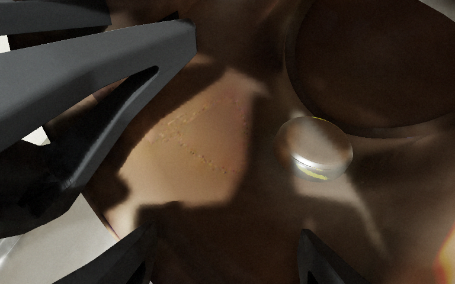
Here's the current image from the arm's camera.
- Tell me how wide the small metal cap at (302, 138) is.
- roughly 4.4 cm
